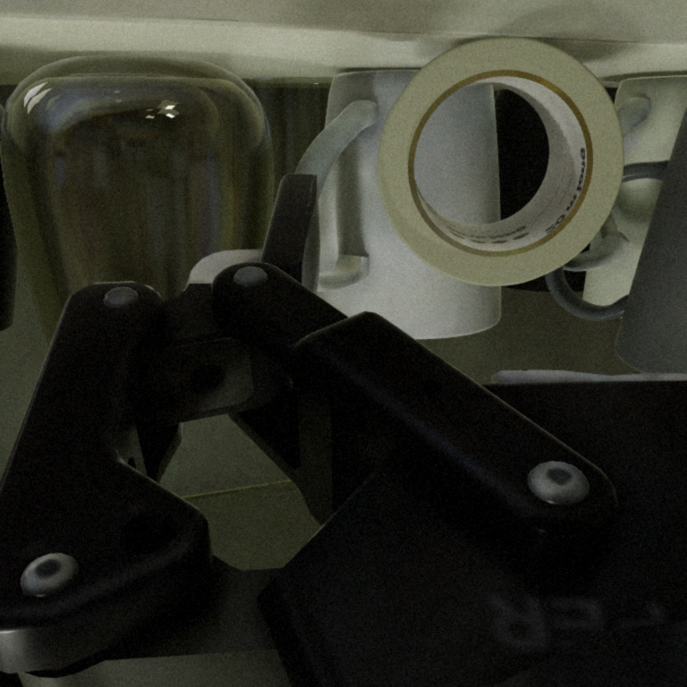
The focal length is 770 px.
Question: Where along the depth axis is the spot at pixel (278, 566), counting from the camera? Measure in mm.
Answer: 444 mm

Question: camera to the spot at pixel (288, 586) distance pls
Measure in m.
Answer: 0.076 m

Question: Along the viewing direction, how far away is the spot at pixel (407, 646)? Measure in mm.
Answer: 70 mm

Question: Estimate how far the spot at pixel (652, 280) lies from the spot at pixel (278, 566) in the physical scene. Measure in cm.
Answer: 27.7 cm

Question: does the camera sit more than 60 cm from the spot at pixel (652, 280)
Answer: nope

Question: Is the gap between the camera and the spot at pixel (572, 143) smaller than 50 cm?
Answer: yep

